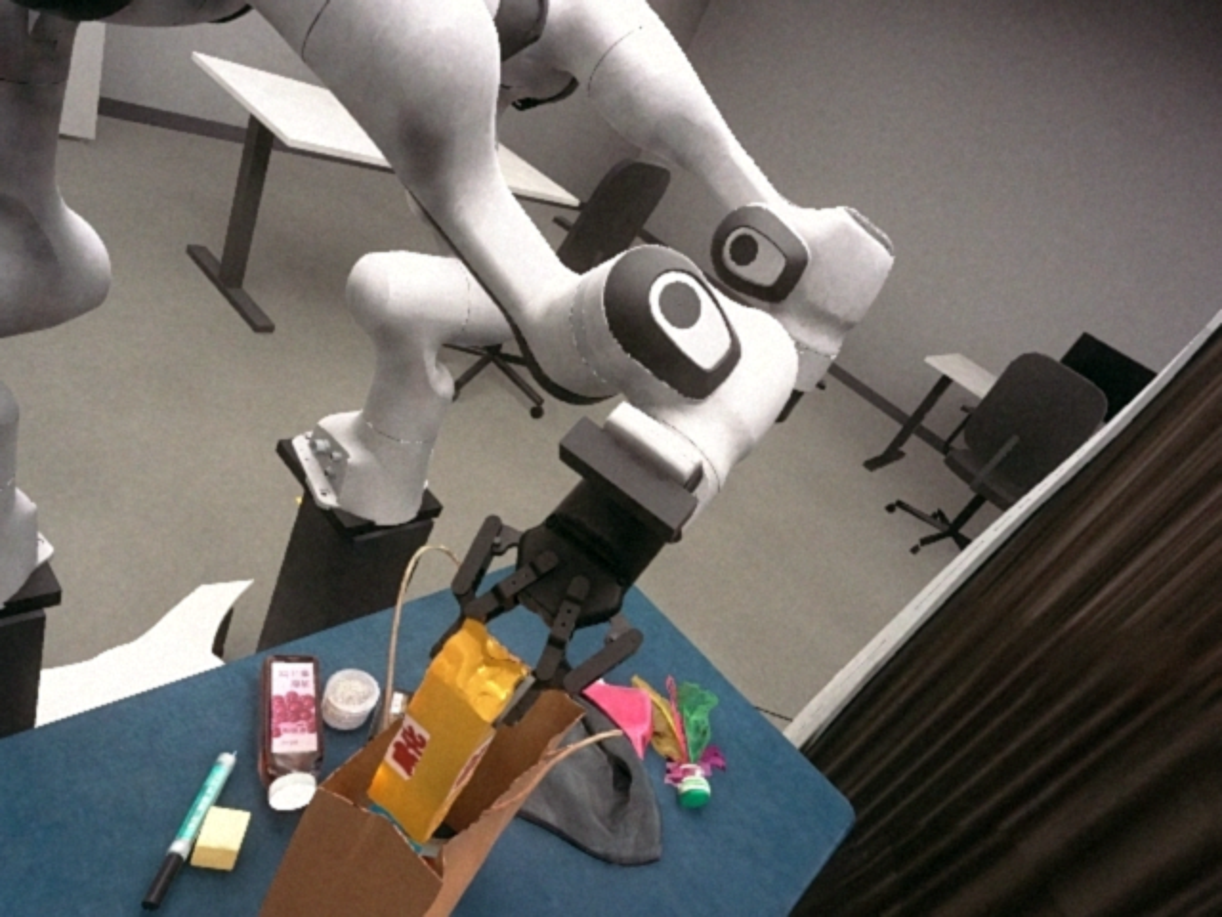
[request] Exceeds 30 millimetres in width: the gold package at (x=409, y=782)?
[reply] yes
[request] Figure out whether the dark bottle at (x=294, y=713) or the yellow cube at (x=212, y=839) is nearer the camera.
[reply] yellow cube
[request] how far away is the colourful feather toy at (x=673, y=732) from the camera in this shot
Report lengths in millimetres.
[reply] 985
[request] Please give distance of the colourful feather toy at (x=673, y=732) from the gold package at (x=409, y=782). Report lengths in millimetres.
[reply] 563
